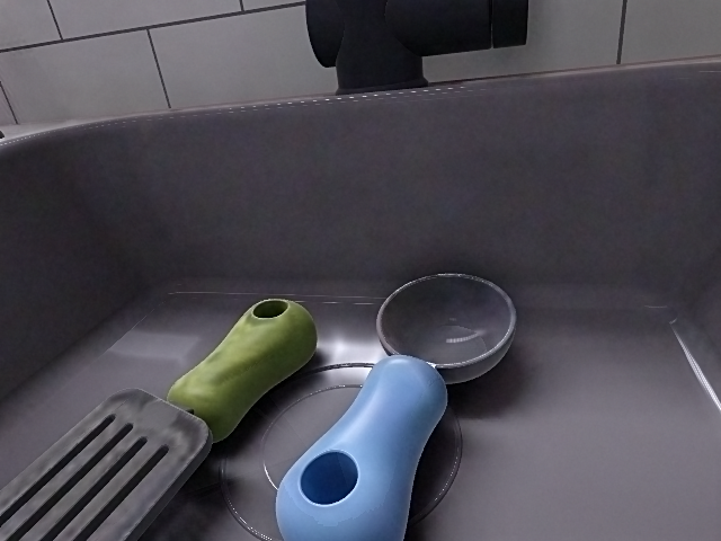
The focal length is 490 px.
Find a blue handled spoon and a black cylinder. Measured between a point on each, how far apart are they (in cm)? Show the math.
Blue handled spoon: pixel (400, 404), depth ≈ 9.5 cm
Black cylinder: pixel (515, 17), depth ≈ 14.6 cm
Difference in the image plane ≈ 10.9 cm
Depth difference = 14.6 - 9.5 = 5.1 cm
Straight-line distance = √(difference in the image plane² + depth difference²) = √(10.9² + 5.1²) = 12.0 cm
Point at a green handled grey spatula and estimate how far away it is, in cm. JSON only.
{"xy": [153, 445], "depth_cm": 10.0}
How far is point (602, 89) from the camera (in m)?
0.131
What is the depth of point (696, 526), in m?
0.087
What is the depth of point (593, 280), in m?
0.152
